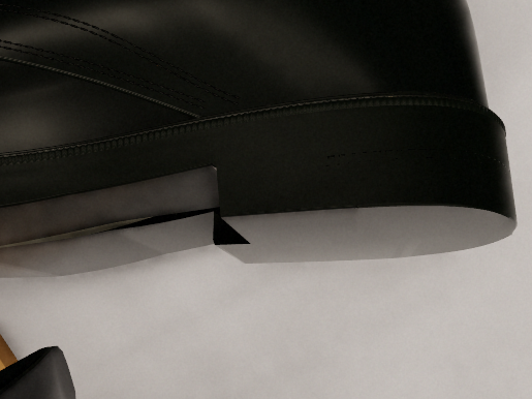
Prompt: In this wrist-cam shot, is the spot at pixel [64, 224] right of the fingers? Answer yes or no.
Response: no

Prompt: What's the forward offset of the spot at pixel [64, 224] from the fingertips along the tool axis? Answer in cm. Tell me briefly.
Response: 7.0 cm from the fingertips.

